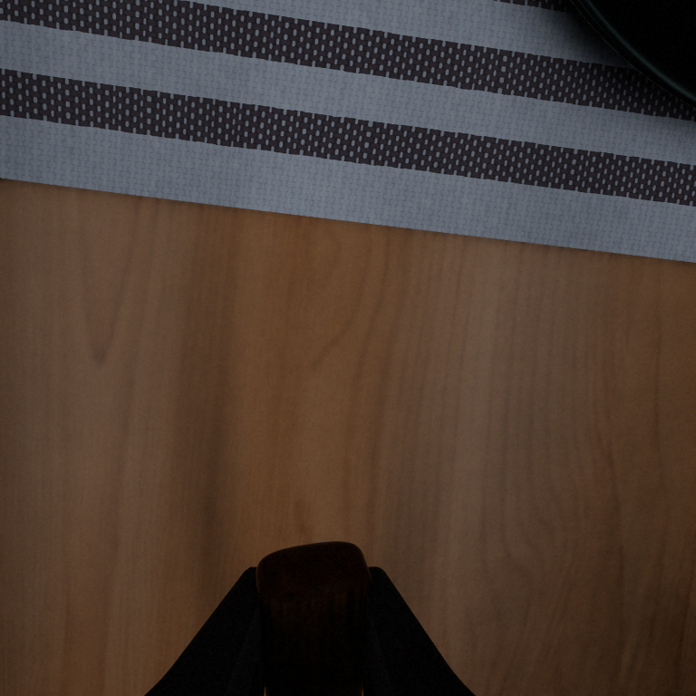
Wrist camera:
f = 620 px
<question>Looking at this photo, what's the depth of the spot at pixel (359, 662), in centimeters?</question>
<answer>Around 9.8 centimeters.</answer>
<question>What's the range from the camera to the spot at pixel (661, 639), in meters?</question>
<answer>The depth is 0.215 meters.</answer>
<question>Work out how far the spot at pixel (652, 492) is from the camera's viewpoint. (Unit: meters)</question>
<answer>It's 0.203 meters away.</answer>
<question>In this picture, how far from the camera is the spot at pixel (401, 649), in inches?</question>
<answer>It's roughly 2.9 inches from the lens.</answer>
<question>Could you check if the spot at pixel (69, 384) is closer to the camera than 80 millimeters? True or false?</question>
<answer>False.</answer>
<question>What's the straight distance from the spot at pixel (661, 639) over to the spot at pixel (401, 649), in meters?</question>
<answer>~0.186 meters</answer>
